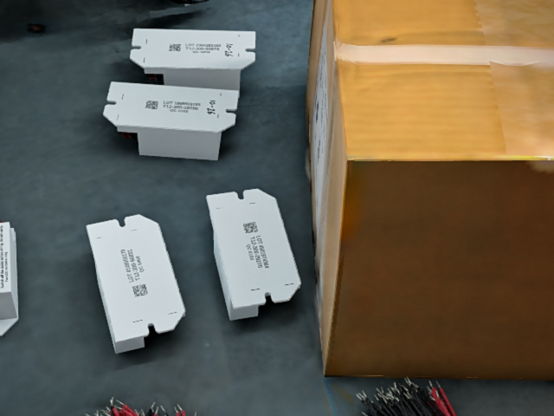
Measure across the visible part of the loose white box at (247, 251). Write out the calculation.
Physical span ≈ 4.5 cm
Opposite edges: (215, 259), (289, 242)
Span in pixels = √((289 - 215)² + (259 - 242)²) = 76 px
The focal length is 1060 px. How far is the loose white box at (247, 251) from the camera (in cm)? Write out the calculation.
Depth = focal length · physical span / span in pixels = 1060 · 4.5 / 76 = 62.8 cm
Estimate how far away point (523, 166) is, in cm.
45.6
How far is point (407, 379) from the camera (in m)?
0.563
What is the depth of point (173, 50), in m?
0.710
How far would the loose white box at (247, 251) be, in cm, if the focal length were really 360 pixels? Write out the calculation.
Depth = focal length · physical span / span in pixels = 360 · 4.5 / 76 = 21.3 cm
